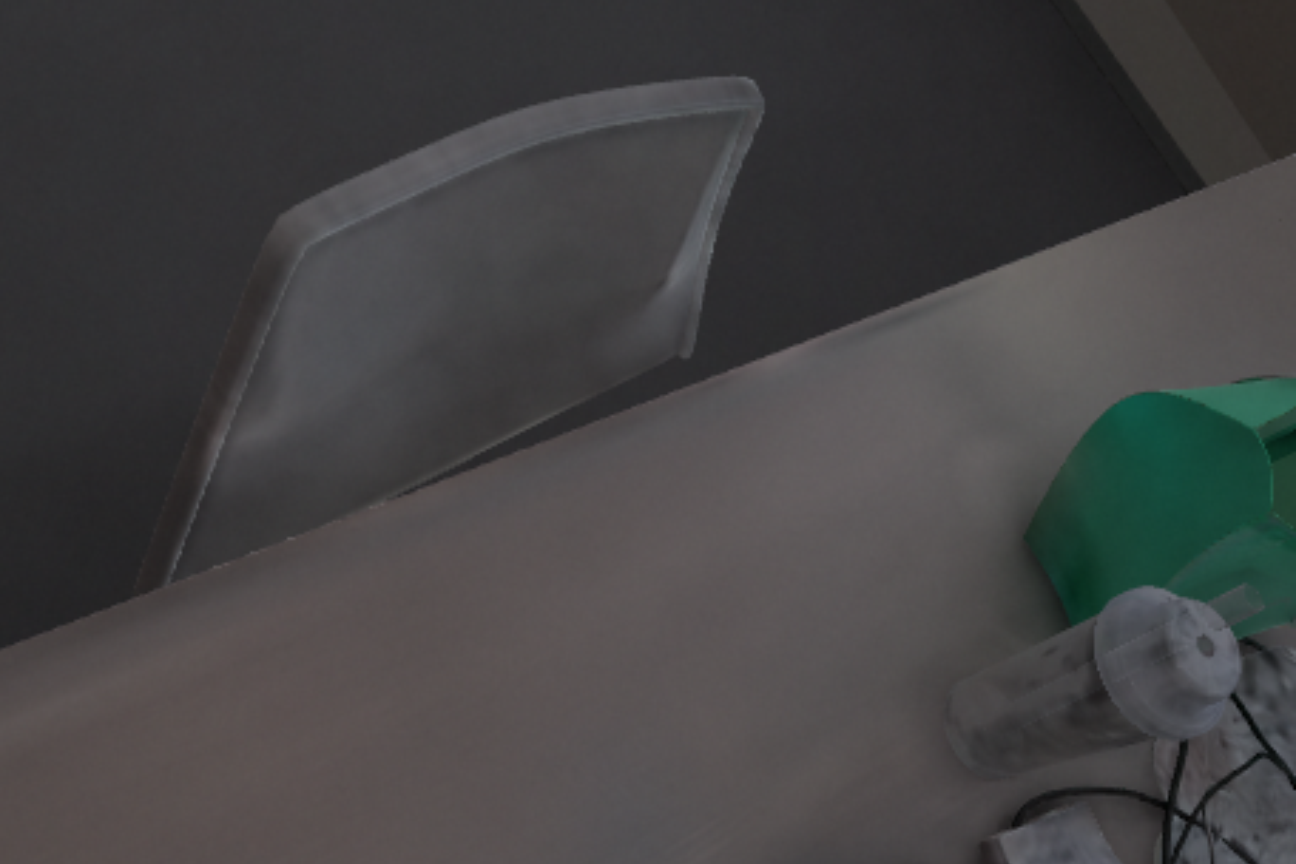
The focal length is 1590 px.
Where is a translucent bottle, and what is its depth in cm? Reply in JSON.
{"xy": [1084, 692], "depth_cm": 98.9}
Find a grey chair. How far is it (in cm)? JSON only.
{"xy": [578, 220], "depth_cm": 107.4}
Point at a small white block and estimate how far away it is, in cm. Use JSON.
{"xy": [1070, 854], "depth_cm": 108.6}
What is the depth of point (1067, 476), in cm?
116.7
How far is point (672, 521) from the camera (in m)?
1.08
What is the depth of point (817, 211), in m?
2.36
